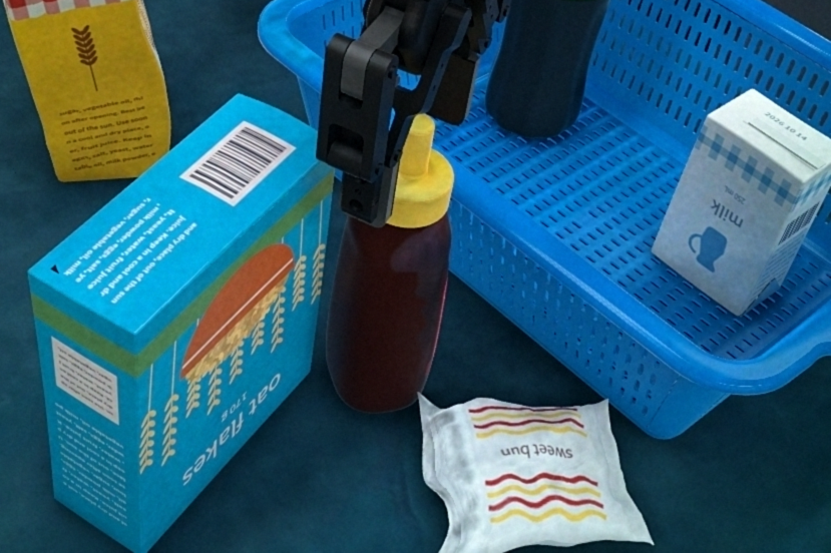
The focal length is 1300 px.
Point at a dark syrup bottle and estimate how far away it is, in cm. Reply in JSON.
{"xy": [368, 307], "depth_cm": 61.0}
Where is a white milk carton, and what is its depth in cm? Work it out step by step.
Location: (713, 211)
Edges: (700, 290), (787, 112)
Apparent size = √((787 - 700)² + (290 - 112)²) = 198 px
Physical size ≈ 11.3 cm
Depth = focal length · physical size / apparent size = 1300 · 11.3 / 198 = 74.2 cm
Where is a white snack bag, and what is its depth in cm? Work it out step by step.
Location: (482, 452)
Edges: (423, 474), (619, 463)
Apparent size = √((619 - 423)² + (474 - 463)²) = 196 px
Physical size ≈ 9.8 cm
Depth = focal length · physical size / apparent size = 1300 · 9.8 / 196 = 65.0 cm
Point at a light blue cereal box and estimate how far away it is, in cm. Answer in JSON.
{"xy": [179, 319], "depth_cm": 51.7}
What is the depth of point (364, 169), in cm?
49.8
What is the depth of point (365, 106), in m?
0.476
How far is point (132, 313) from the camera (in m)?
0.497
